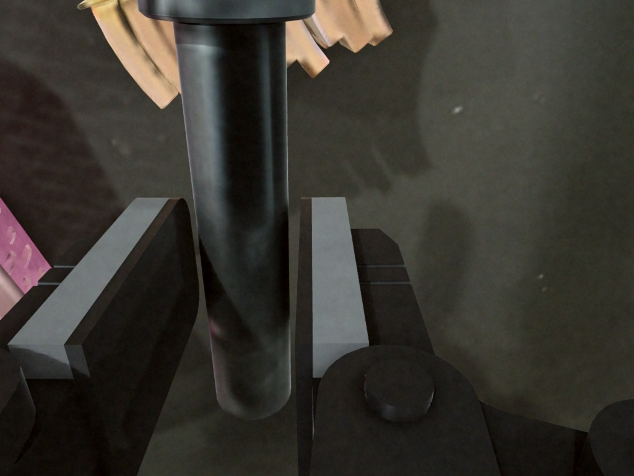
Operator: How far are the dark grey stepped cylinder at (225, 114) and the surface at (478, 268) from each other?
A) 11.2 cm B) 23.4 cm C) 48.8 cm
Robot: B) 23.4 cm
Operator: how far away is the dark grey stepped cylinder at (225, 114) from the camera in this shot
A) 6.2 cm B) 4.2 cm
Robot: A) 6.2 cm
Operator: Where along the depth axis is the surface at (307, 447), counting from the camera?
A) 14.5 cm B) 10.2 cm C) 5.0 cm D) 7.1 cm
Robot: C) 5.0 cm
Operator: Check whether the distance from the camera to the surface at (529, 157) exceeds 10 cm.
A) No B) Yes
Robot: B) Yes
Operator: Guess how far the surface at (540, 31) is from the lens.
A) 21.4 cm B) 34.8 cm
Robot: A) 21.4 cm
